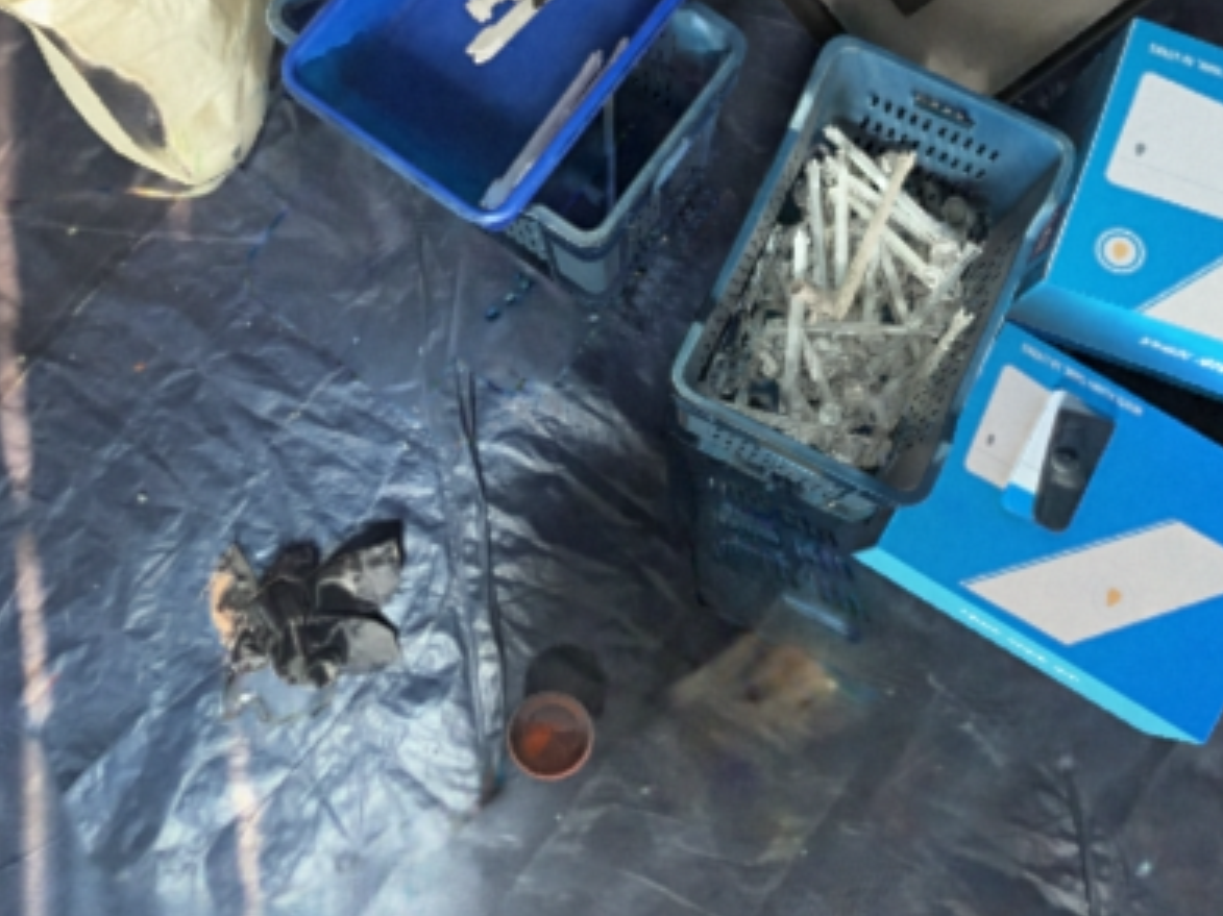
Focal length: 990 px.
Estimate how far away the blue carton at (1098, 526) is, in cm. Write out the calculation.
Real span ≈ 36.3 cm
Opposite edges: (1022, 656), (1164, 416)
Apparent span = √((1164 - 1022)² + (656 - 416)²) = 279 px
Depth = focal length · real span / apparent span = 990 · 36.3 / 279 = 128.8 cm
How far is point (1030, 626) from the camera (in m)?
1.259
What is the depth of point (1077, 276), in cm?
117.1
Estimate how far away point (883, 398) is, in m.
1.298
